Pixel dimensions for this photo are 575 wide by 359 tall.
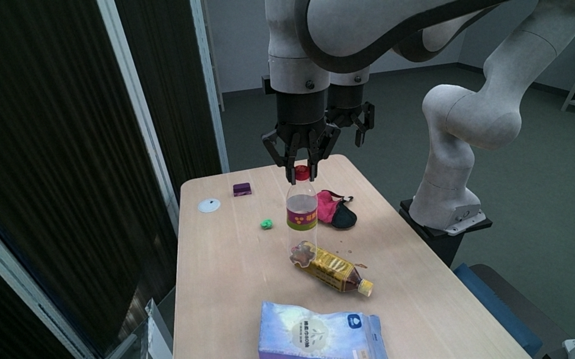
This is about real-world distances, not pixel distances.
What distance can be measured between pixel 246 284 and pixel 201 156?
842 millimetres

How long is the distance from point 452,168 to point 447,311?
35.1 centimetres

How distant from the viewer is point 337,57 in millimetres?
270

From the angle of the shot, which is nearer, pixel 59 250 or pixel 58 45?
pixel 58 45

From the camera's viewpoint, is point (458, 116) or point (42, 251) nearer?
point (458, 116)

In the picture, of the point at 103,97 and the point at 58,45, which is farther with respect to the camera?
the point at 103,97

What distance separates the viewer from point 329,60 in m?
0.277

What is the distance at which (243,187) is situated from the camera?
103.4cm

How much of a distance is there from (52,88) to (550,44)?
1.150 metres

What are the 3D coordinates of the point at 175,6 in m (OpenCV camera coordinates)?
(-0.430, -0.665, 1.110)

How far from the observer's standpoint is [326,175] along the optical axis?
1.139 meters

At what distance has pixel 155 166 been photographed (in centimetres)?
107.9

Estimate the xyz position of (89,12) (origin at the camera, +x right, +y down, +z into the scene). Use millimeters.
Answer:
(-522, -441, 760)

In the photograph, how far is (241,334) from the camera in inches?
24.88

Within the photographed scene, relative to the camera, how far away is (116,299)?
1027 millimetres

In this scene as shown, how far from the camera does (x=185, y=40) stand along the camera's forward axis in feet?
3.921

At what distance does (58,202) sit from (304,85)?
78.0 centimetres
